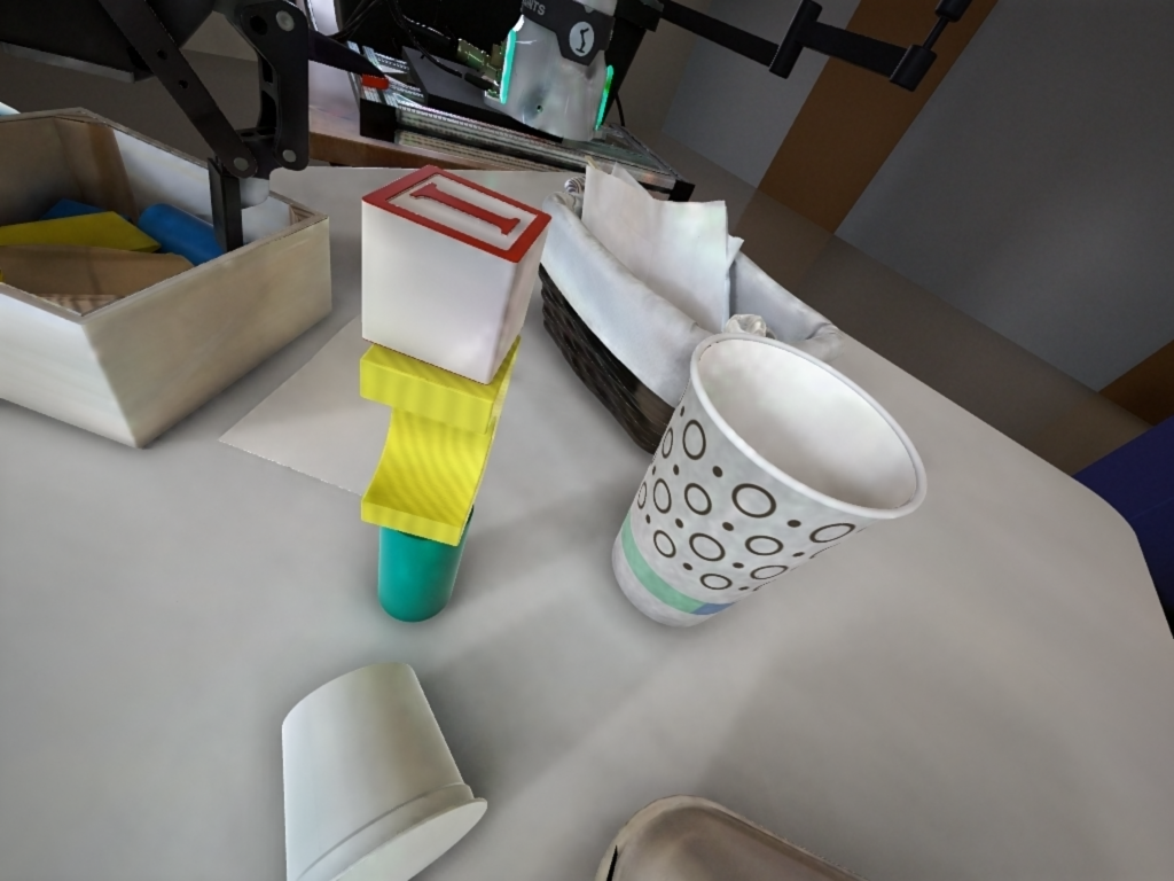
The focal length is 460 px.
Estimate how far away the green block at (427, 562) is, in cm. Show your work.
Actual size ~ 2.7 cm
Edge pixels: (379, 561), (459, 564)
Apparent size = sqrt((459 - 379)**2 + (564 - 561)**2) = 80 px
Distance = focal length * actual size / apparent size = 460 * 2.7 / 80 = 15.5 cm
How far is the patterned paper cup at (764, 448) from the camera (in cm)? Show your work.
Actual size ~ 11.4 cm
Edge pixels: (623, 522), (868, 394)
Apparent size = sqrt((868 - 623)**2 + (522 - 394)**2) = 276 px
Distance = focal length * actual size / apparent size = 460 * 11.4 / 276 = 19.0 cm
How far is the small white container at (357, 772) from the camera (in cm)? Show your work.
Actual size ~ 4.3 cm
Edge pixels: (283, 775), (457, 769)
Apparent size = sqrt((457 - 283)**2 + (775 - 769)**2) = 174 px
Distance = focal length * actual size / apparent size = 460 * 4.3 / 174 = 11.4 cm
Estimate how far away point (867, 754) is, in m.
0.204
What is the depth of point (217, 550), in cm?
17.6
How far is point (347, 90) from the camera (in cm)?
65.7
